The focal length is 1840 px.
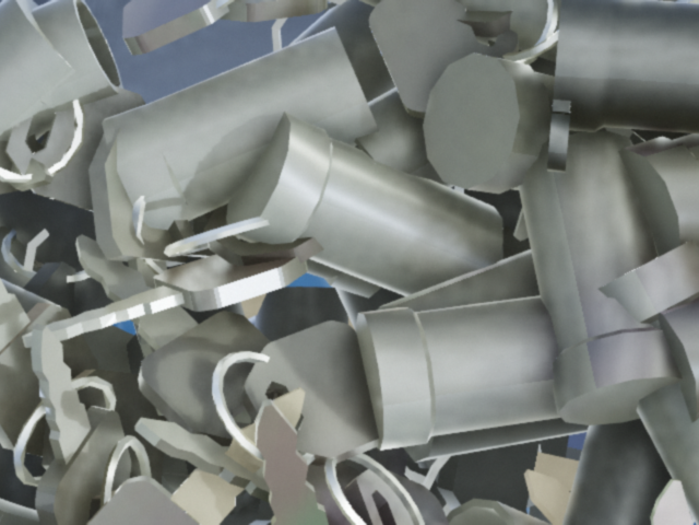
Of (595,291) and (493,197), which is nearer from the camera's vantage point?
(595,291)

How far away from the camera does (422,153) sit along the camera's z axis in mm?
331

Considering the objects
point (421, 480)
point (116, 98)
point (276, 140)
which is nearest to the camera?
point (276, 140)

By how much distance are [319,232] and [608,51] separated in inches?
2.33

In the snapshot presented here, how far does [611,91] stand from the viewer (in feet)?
0.985

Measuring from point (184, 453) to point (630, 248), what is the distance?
0.265ft

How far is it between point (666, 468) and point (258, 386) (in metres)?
0.073

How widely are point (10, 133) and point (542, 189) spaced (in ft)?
0.324

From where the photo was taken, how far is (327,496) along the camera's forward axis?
1.007 ft

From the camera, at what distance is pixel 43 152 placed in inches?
13.28

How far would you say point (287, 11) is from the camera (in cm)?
33.4

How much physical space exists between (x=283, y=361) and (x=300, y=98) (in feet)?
0.153

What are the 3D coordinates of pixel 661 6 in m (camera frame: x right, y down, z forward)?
(0.051, -0.042, 0.303)

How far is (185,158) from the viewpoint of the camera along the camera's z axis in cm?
32.3

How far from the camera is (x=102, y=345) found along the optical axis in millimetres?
367

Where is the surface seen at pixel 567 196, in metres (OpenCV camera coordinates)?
(0.037, -0.011, 0.309)

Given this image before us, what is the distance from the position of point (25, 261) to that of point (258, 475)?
9.3 cm

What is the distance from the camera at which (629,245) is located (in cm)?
30.5

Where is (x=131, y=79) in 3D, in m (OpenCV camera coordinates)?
(-0.046, -0.039, 0.388)

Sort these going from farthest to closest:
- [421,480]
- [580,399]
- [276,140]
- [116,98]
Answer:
[421,480]
[116,98]
[276,140]
[580,399]

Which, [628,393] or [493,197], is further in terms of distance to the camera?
[493,197]

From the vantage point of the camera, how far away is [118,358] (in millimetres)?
369

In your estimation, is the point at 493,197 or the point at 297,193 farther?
the point at 493,197
